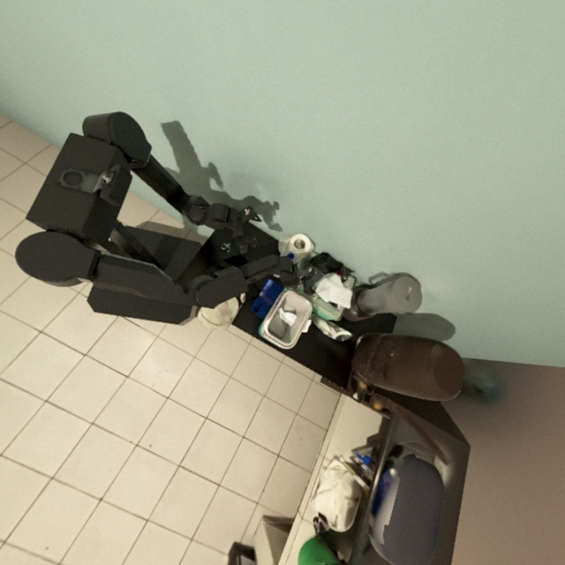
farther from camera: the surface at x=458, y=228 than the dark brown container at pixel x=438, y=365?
No
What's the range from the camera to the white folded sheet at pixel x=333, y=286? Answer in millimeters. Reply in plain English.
The depth is 1110 mm.
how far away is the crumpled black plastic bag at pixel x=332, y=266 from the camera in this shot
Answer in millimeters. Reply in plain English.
I'd say 1126 mm.
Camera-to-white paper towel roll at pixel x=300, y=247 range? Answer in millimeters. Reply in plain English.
Close to 1134 mm.
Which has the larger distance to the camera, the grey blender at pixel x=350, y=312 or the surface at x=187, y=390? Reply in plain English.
Probably the surface at x=187, y=390.
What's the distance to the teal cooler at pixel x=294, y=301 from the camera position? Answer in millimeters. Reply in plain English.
Maybe 1087 mm.
